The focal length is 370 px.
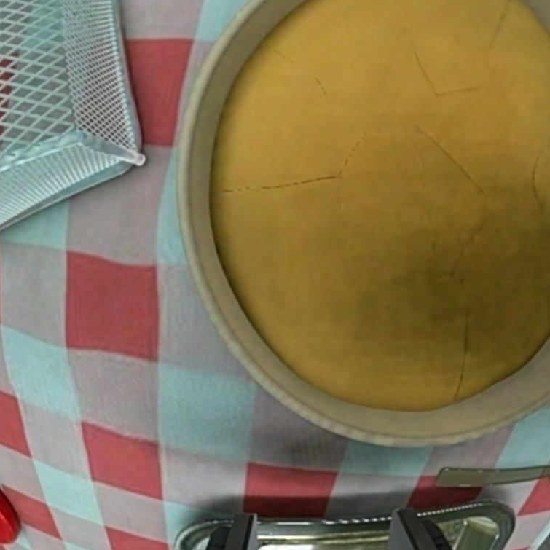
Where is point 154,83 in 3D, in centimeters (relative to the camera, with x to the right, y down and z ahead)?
(-4.3, -6.7, 11.3)

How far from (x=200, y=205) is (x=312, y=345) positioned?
0.126ft

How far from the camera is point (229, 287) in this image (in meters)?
0.079

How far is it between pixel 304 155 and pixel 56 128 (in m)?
0.107

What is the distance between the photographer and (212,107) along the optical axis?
0.220ft

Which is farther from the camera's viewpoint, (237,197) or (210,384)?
(210,384)

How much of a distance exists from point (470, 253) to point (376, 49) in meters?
0.050

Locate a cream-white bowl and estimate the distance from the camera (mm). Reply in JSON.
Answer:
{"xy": [507, 397], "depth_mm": 79}

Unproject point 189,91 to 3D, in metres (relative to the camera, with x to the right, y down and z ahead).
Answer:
(-0.030, -0.063, 0.113)

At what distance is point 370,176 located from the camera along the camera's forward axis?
2.88 inches

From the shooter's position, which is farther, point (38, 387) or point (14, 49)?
point (38, 387)

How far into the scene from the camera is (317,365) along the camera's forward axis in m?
0.080

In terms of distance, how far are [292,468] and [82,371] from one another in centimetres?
10.1

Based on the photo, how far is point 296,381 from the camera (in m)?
0.080

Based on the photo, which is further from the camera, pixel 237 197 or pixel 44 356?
pixel 44 356

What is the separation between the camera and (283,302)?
3.15 inches

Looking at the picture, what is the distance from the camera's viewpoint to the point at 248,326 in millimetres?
79

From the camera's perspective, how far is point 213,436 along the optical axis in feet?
0.472
